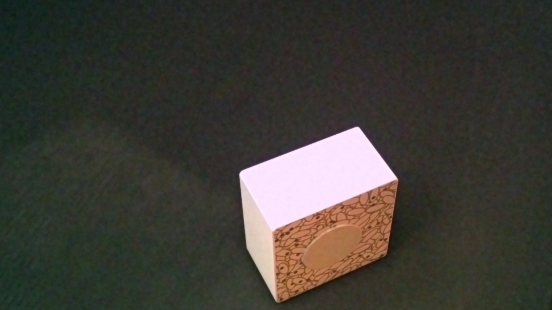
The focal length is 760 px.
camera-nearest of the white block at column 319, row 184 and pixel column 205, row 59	The white block at column 319, row 184.
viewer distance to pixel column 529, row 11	29.7 cm.
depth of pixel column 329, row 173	19.9 cm.
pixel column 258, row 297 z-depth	21.8 cm.
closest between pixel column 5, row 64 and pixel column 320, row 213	Pixel column 320, row 213.
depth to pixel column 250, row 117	26.4 cm.
